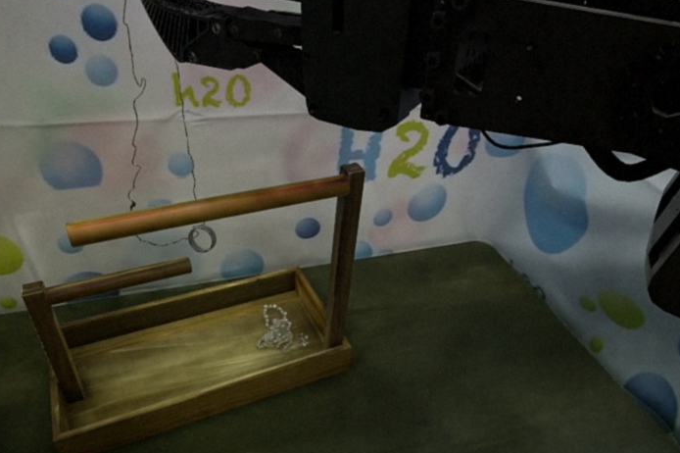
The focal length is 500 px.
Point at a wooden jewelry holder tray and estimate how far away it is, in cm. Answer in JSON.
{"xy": [170, 339], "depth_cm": 58.6}
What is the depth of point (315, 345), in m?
0.59
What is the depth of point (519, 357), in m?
0.60
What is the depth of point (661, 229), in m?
0.19
